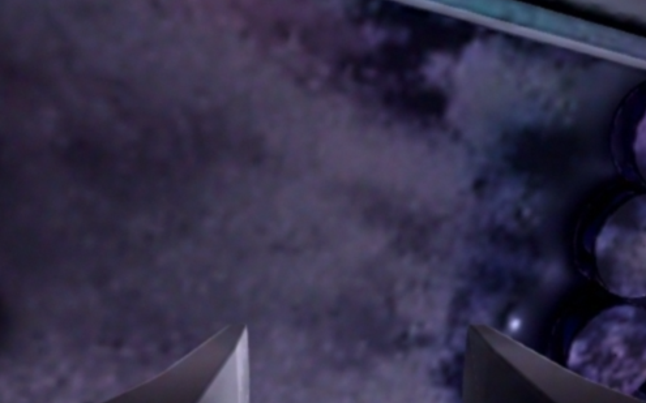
Relative to the camera, pixel [375, 47] sits at a depth of 19.6cm.
From where the picture was taken, pixel [201, 359] is about 11.0cm away.
The distance from pixel [375, 47] to pixel [300, 378] is 8.4cm.
The distance from pixel [73, 223] to pixel [262, 311] is 5.0cm.
Measured from the camera, pixel [73, 223] is 18.7cm away.
The camera sees pixel [332, 77] at a depth of 19.5cm.
